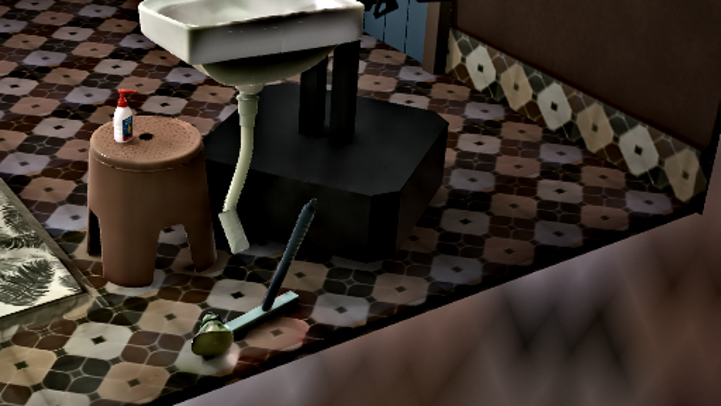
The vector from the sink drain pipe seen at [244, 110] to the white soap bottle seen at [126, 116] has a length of 0.54 m.
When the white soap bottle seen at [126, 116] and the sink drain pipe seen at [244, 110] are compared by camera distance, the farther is the white soap bottle.
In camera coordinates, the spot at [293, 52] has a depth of 2.49 m.
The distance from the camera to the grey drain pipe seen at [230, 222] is 2.59 m.
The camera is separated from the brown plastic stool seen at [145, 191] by 2.97 m.
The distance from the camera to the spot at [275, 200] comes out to 3.18 m.
